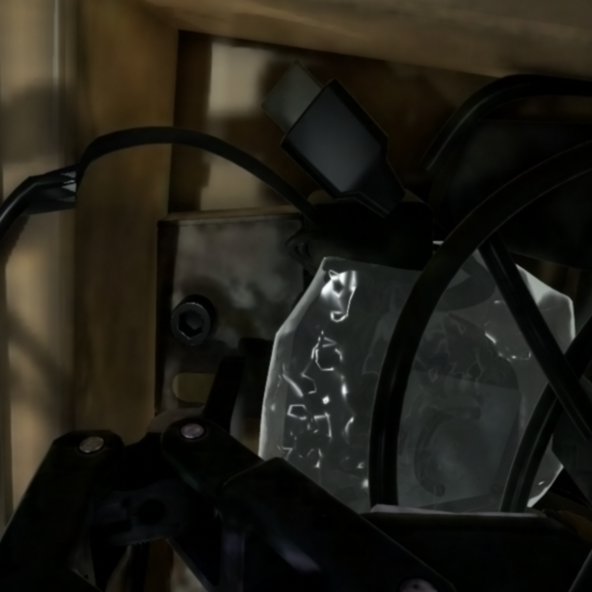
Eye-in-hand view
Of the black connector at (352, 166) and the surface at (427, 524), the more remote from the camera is the black connector at (352, 166).
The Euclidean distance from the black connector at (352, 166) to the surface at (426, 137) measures 0.048 m.
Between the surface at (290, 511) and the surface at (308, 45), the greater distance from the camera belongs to the surface at (308, 45).
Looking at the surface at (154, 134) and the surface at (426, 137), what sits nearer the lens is the surface at (154, 134).
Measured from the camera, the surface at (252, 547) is 0.092 m away.
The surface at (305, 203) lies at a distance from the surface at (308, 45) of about 0.052 m.
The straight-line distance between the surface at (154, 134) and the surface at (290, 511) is 0.075 m.
